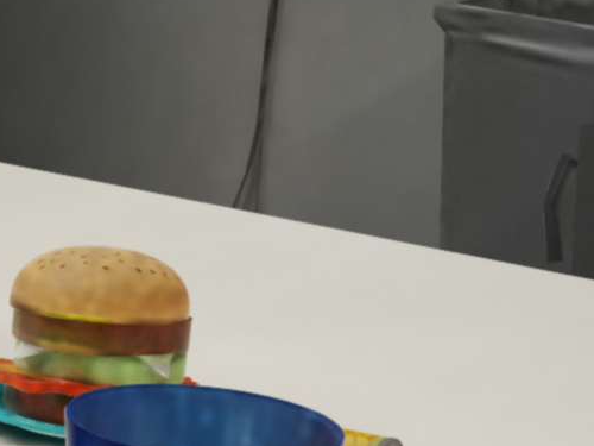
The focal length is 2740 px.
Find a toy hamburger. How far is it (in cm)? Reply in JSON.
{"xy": [99, 288], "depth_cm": 100.8}
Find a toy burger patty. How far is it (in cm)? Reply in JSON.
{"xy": [68, 339], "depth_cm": 100.8}
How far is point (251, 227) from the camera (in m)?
1.462
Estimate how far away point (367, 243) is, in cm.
145.8
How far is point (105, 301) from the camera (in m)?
1.007
